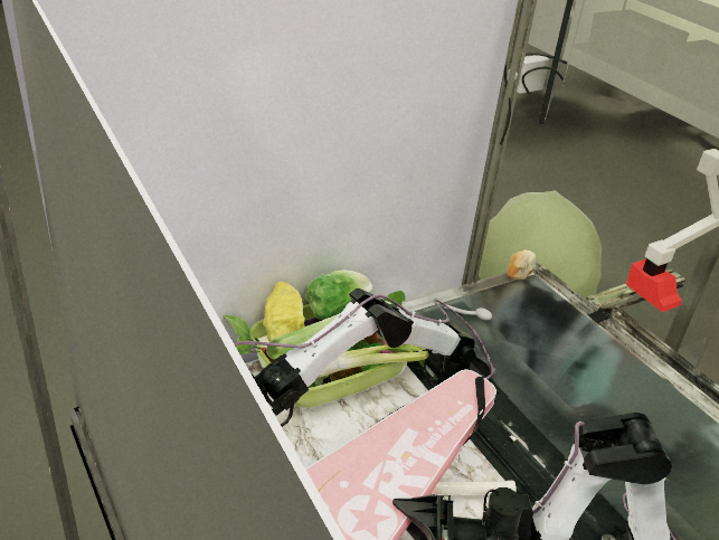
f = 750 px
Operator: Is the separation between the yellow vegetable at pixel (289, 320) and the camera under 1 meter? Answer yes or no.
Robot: No
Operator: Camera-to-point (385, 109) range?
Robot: Roughly 1.67 meters
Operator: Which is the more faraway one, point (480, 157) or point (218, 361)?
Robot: Point (480, 157)
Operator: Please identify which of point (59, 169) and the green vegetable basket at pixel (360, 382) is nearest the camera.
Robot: Point (59, 169)
